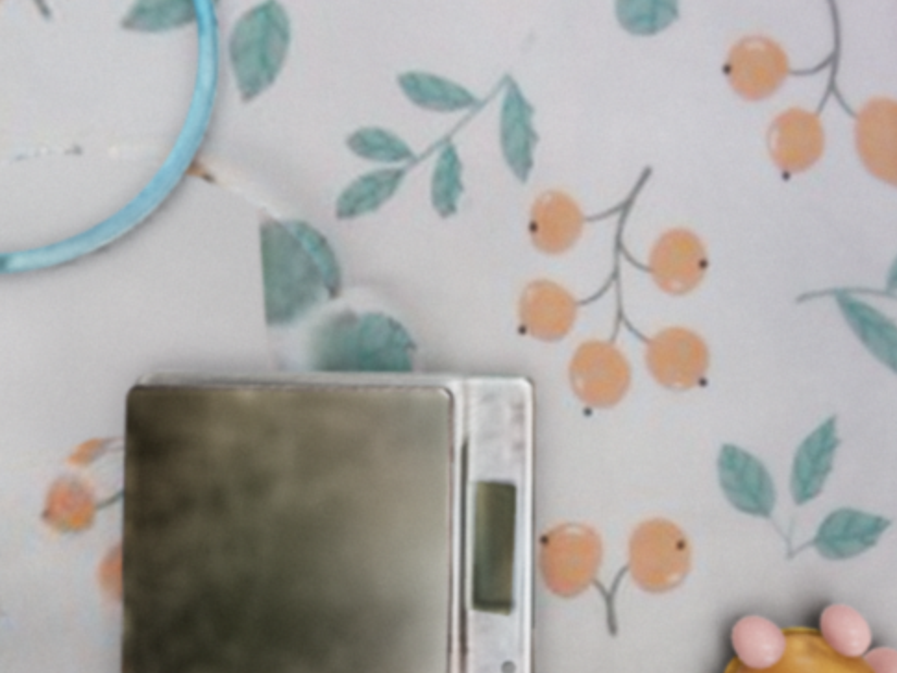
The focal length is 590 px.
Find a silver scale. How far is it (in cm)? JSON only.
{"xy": [258, 489], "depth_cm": 17.7}
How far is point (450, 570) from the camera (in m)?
0.18
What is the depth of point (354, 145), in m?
0.20
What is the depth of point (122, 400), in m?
0.19
